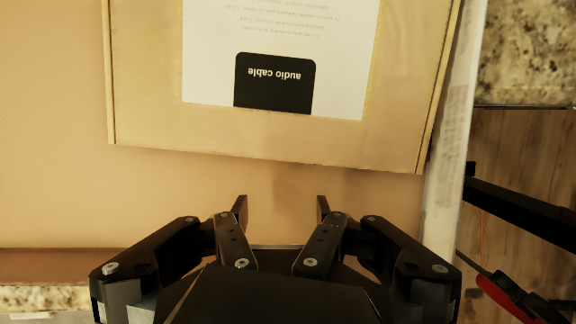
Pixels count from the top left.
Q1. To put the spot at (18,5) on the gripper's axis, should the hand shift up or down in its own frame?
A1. up

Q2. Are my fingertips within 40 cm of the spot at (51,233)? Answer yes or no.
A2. yes

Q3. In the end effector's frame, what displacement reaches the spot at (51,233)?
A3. left by 20.3 cm / down by 3.4 cm / forward by 2.3 cm

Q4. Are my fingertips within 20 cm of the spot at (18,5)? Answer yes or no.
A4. no

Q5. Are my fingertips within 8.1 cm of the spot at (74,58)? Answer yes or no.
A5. no

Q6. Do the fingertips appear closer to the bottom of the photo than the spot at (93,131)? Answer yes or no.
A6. yes

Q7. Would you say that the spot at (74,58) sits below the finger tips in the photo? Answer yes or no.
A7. no

